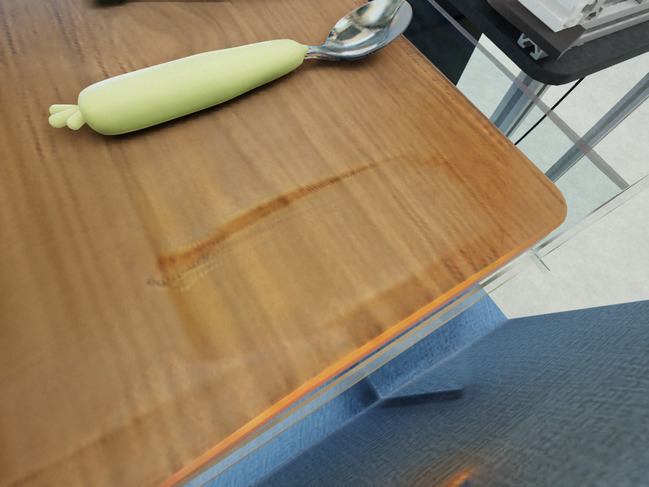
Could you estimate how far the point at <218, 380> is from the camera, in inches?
~4.1 inches

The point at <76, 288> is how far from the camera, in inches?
~4.4 inches

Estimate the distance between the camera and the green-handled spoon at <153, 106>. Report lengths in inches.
~5.2 inches

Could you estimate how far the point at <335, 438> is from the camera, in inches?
~10.3 inches

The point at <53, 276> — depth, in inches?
~4.5 inches

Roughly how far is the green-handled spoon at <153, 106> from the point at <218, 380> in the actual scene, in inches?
~3.9 inches

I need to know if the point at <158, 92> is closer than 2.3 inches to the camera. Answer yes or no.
No

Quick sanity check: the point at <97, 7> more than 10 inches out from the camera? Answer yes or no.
No

